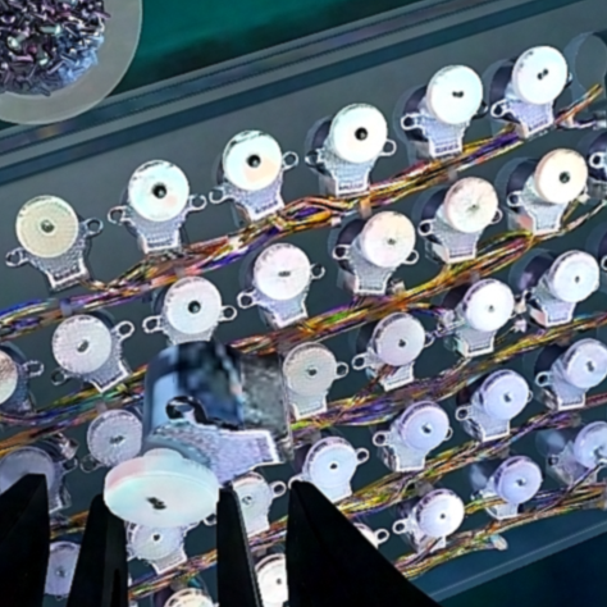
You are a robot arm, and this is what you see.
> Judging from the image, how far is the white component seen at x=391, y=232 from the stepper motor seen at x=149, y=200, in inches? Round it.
4 inches
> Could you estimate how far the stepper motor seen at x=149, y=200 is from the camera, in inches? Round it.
10 inches
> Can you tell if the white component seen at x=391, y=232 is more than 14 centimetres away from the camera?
Yep
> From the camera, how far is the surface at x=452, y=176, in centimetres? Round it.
32 centimetres
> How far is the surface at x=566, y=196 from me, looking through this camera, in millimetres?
326 millimetres
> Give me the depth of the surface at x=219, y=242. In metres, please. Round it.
0.29 metres
